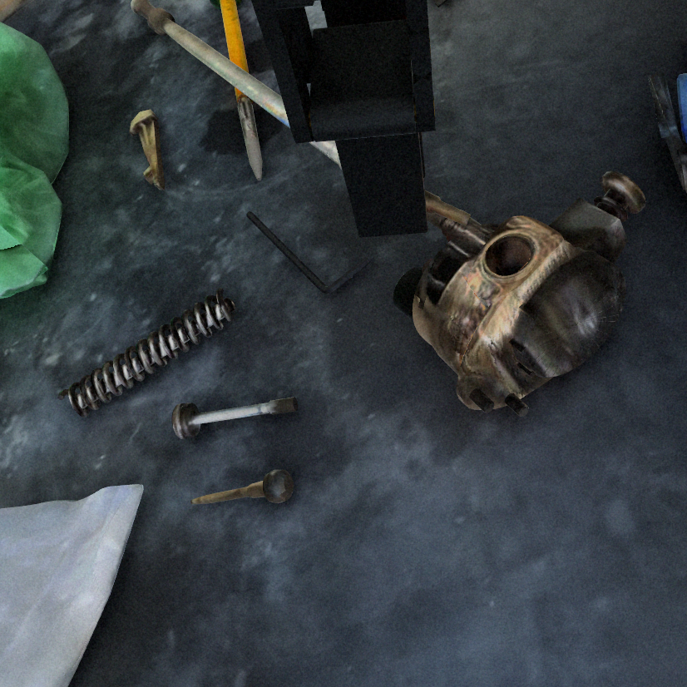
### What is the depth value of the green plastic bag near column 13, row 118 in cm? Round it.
about 48 centimeters

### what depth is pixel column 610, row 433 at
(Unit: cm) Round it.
about 29 centimeters

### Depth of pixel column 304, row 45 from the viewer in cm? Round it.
about 18 centimeters

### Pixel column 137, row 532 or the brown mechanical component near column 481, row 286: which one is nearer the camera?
the brown mechanical component near column 481, row 286

